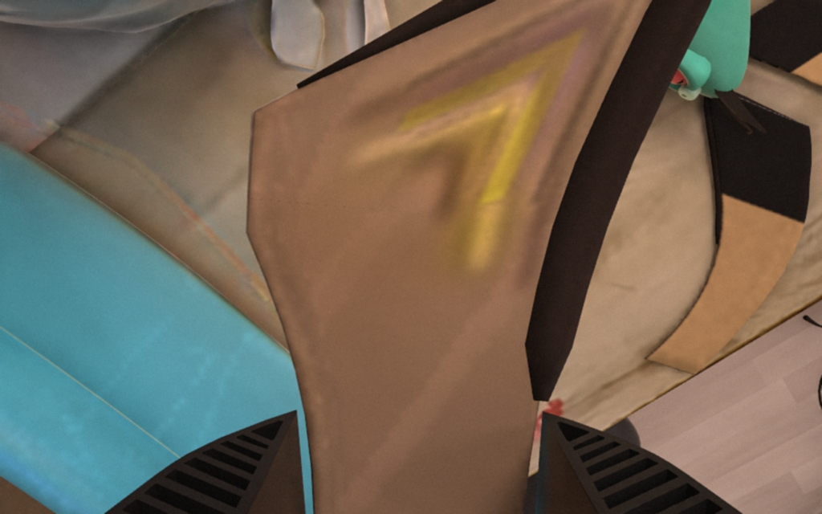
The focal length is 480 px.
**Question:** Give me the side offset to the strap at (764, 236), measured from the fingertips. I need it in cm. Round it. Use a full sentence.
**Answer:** For the fingers to line up with the strap at (764, 236), the hand should shift 20 centimetres to the right.

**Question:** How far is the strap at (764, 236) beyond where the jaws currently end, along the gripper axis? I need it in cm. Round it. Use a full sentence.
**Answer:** Looking down the gripper's axis, the fingertips are behind the strap at (764, 236) by 19 centimetres.

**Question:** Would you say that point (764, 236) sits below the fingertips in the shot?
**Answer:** No.

